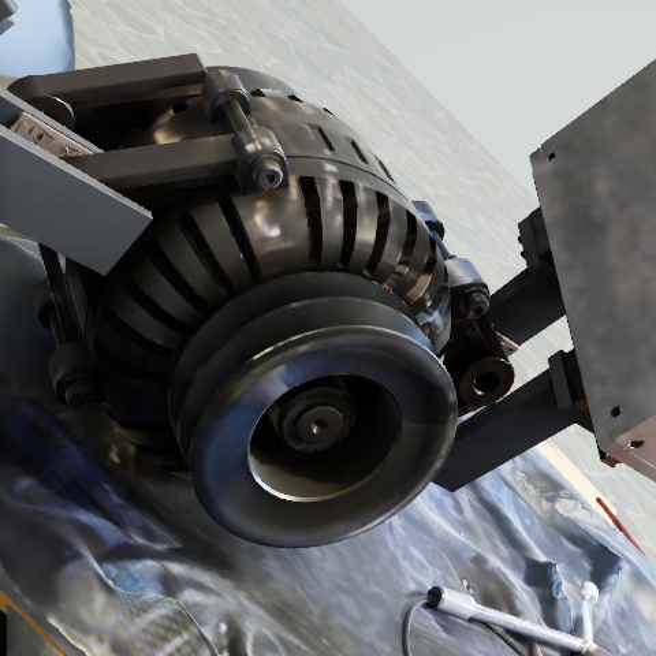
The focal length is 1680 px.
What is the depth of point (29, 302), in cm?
64.2
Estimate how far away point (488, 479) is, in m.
0.848
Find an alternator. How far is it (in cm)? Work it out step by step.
Position in the image: (315, 379)
Opposite edges: (108, 414), (352, 128)
Size in the image = sqrt((352 - 108)^2 + (414 - 128)^2) = 376 px
True size ≈ 13.5 cm
Distance from the camera = focal length * true size / size in the image = 1680 * 13.5 / 376 = 60.3 cm
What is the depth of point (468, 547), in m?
0.752
